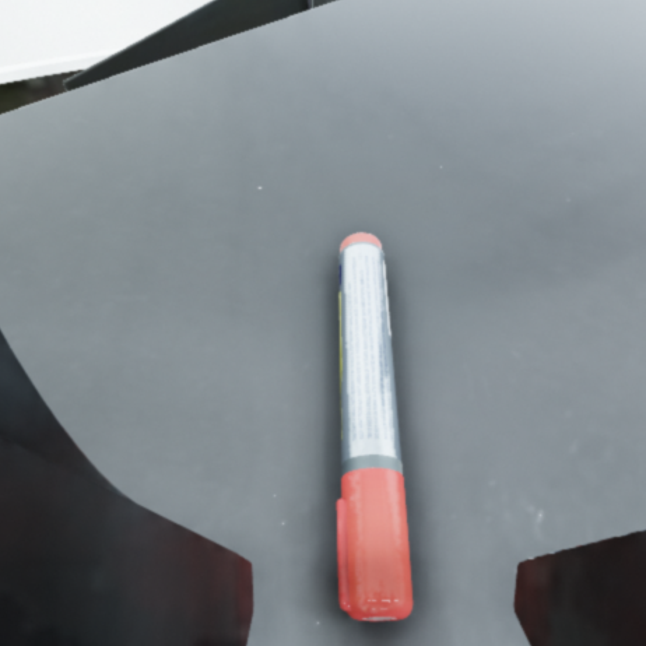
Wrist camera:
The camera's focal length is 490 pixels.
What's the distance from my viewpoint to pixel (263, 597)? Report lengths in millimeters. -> About 131 millimeters.
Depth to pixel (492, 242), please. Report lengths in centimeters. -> Close to 21.3 centimeters.
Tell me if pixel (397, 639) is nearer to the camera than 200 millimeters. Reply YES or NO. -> YES
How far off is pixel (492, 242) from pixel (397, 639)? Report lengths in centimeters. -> It's about 15.5 centimeters.
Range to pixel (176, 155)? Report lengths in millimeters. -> Close to 242 millimeters.
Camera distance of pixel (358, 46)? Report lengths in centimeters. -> Close to 31.0 centimeters.
